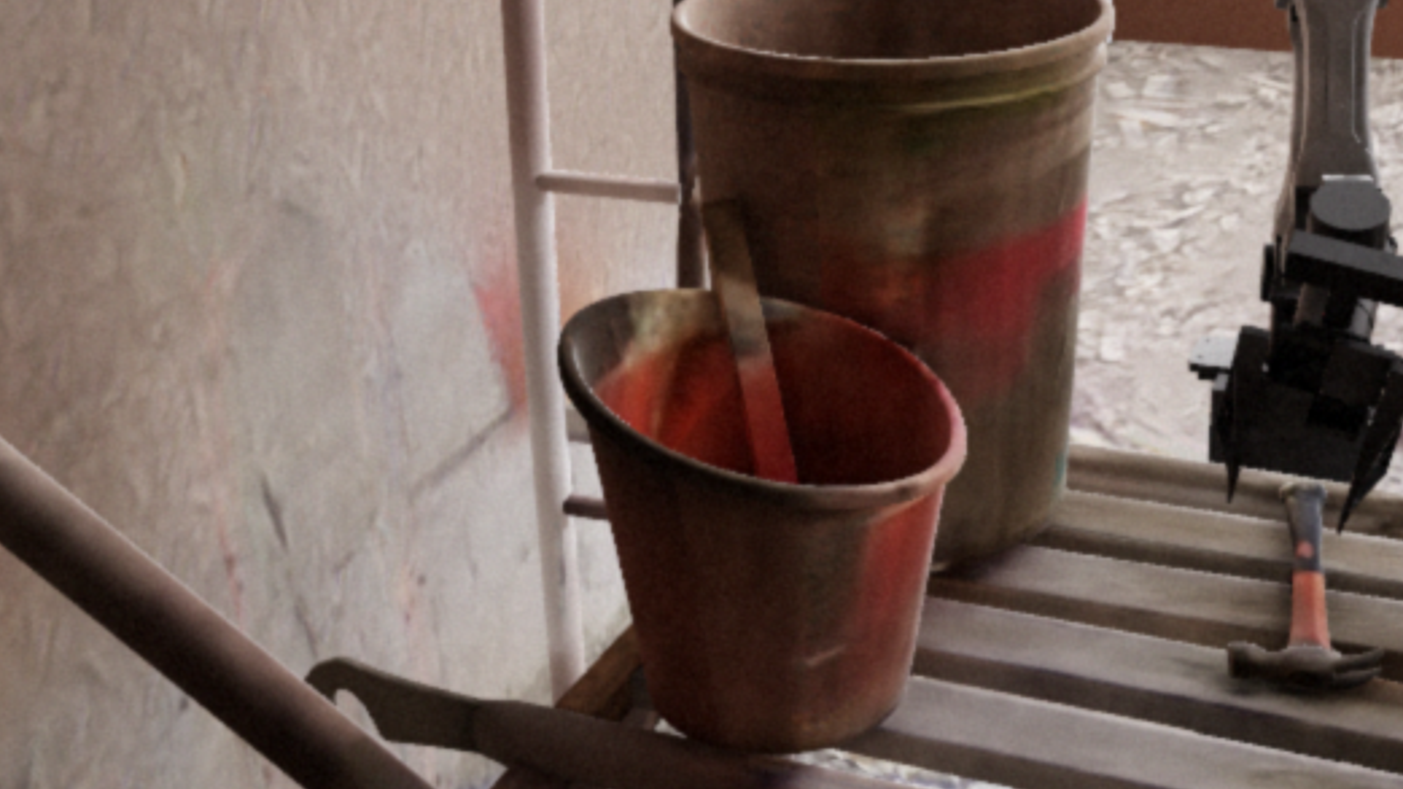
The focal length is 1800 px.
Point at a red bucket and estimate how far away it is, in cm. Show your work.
Pixel: (747, 650)
Edges: (617, 551), (966, 452)
Apparent size = sqrt((966 - 617)^2 + (551 - 452)^2) = 363 px
Actual size ≈ 21.9 cm
Depth = focal length * actual size / apparent size = 1800 * 21.9 / 363 = 108.6 cm
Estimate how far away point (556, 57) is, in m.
2.542
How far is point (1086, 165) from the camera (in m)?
1.282
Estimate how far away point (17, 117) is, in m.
1.583
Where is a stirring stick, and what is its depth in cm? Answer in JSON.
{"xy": [733, 316], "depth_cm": 121.7}
